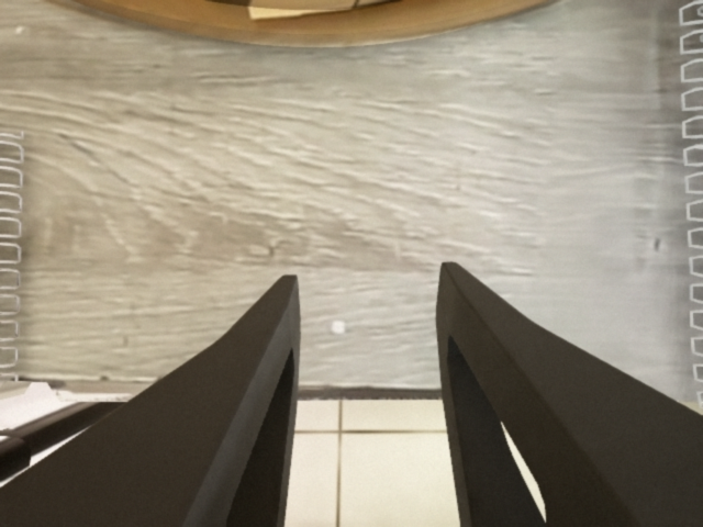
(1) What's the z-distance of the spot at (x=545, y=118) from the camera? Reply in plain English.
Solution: 0.206 meters.
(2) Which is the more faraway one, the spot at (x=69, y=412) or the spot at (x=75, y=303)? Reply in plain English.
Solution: It's the spot at (x=69, y=412).
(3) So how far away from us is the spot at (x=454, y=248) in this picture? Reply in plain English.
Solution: It's about 0.202 meters away.
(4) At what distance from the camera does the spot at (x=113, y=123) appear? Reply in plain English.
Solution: Its depth is about 0.206 meters.
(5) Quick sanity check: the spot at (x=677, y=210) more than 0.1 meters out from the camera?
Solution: Yes.
